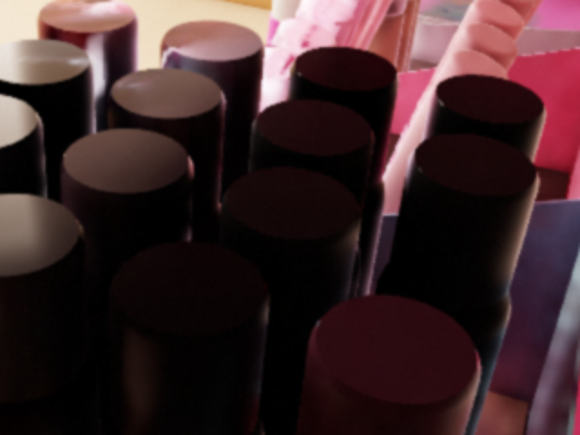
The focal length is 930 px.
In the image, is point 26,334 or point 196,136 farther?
point 196,136

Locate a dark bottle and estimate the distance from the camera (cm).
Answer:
(385, 381), 15.6 cm

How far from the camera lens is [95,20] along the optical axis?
0.882ft

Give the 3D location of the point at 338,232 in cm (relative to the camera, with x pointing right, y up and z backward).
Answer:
(1.0, -0.3, -19.1)

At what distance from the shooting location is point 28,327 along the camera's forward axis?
17.6 cm

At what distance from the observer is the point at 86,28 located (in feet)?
0.866

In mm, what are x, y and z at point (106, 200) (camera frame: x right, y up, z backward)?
(-39, 4, -195)

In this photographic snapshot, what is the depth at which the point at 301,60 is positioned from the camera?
0.846 ft

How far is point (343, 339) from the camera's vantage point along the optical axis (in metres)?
0.163

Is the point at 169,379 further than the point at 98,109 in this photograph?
No

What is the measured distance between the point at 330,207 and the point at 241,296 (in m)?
0.036

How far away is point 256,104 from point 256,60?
0.048 ft

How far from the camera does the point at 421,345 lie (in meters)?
0.164

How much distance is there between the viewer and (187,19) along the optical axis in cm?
170.7

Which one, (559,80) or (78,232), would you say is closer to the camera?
(78,232)

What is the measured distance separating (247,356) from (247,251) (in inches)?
1.13

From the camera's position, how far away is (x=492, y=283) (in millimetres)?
222

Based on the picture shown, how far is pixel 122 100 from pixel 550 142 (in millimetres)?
293
